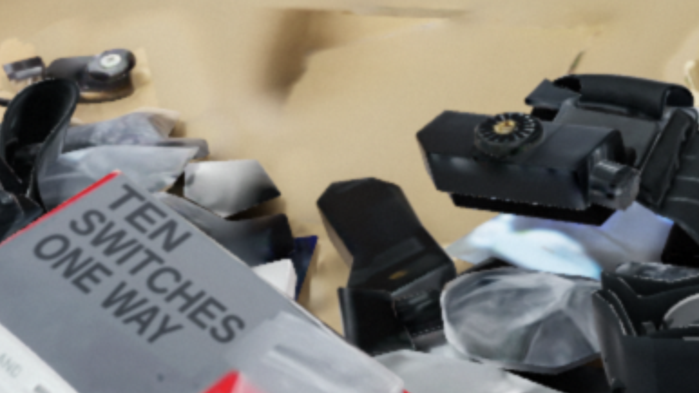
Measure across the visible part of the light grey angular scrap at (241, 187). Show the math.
True size ≈ 3.6 cm
Endpoints: (184, 190), (274, 186)
Apparent size = √((274 - 184)² + (190 - 186)²) = 90 px
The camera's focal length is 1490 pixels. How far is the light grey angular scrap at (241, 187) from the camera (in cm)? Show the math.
Distance from the camera = focal length · true size / apparent size = 1490 · 3.6 / 90 = 59.6 cm
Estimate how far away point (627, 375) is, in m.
0.397
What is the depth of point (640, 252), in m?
0.513
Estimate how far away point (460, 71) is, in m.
0.635
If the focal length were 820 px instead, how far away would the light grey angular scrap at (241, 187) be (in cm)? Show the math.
Distance from the camera = focal length · true size / apparent size = 820 · 3.6 / 90 = 32.8 cm
